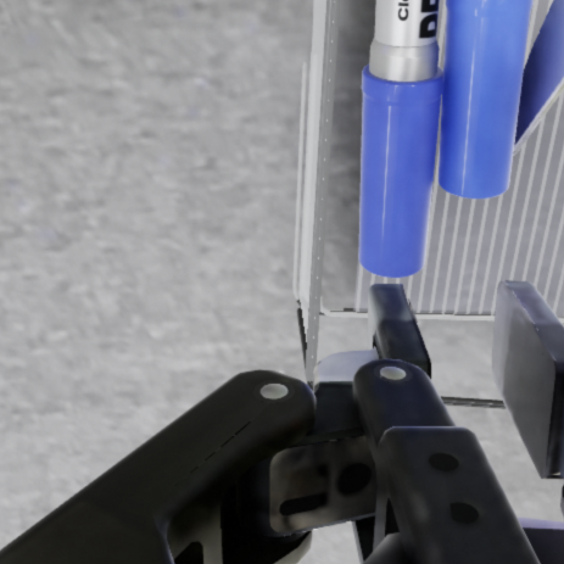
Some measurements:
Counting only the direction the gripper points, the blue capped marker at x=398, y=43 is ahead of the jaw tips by 0.3 in.
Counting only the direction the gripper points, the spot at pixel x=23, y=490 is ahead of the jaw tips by 2.4 in.
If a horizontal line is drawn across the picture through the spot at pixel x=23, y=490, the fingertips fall above it.
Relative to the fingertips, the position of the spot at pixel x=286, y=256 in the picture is higher.
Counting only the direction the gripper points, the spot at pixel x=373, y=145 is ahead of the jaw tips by 0.5 in.
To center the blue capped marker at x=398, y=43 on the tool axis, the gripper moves 0.5 in left and 2.3 in up.
